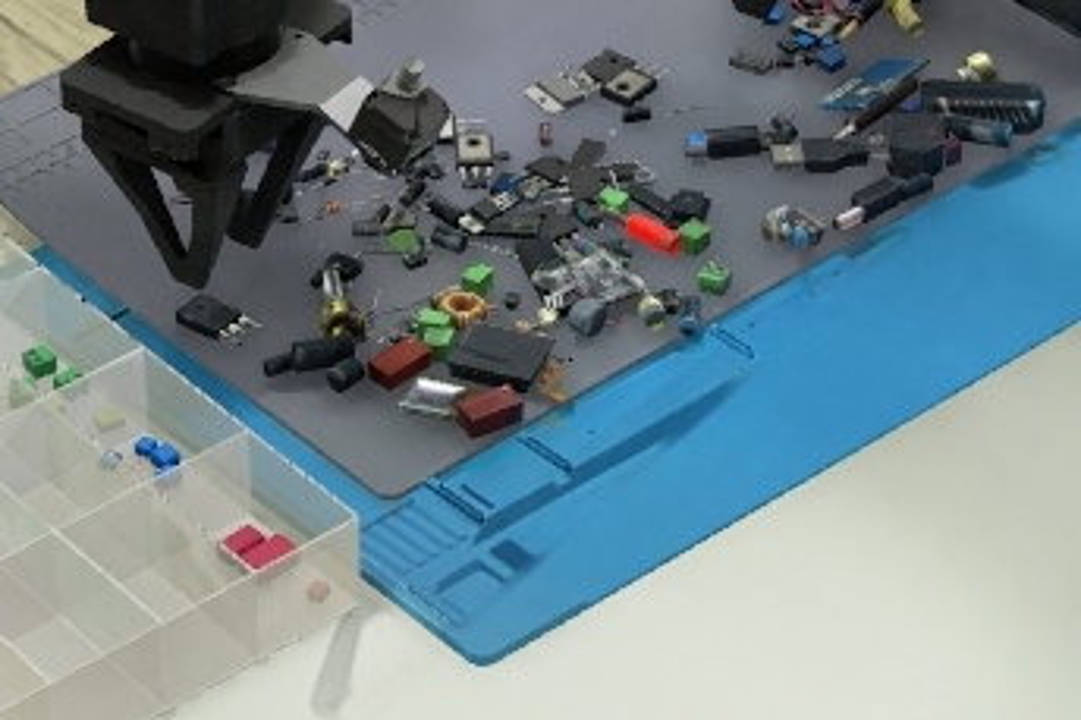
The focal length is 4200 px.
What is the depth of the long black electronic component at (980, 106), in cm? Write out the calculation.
Real size ≈ 5.1 cm
Edge pixels: (918, 104), (1042, 109)
Apparent size = sqrt((1042 - 918)^2 + (109 - 104)^2) = 124 px
Distance = focal length * real size / apparent size = 4200 * 5.1 / 124 = 172.7 cm
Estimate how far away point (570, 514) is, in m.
1.58
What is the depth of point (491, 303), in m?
1.68
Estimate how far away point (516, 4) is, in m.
1.84
